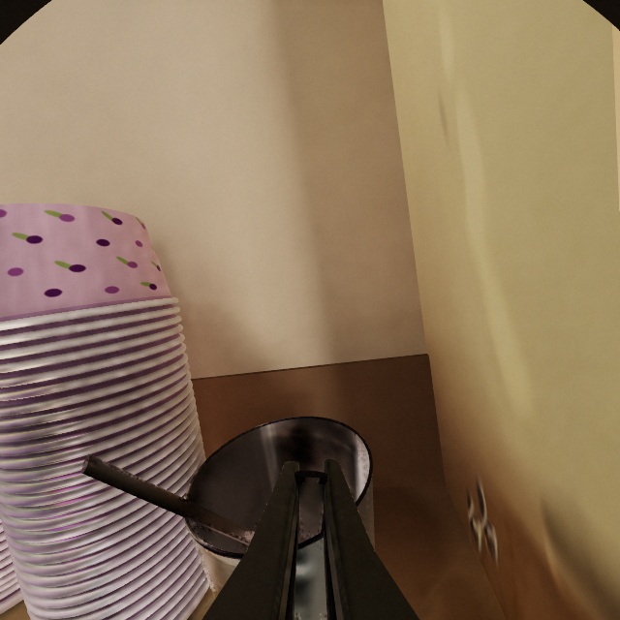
### Would you say the point at (227, 444) lies more than 3 in from where the camera is?
1) No
2) Yes
2)

### Would you say the spatula at pixel (102, 474) lies more than 10 in from where the camera is?
1) Yes
2) No
2)

### Would you say the point at (77, 529) lies more than 4 in from where the camera is?
1) Yes
2) No
1)

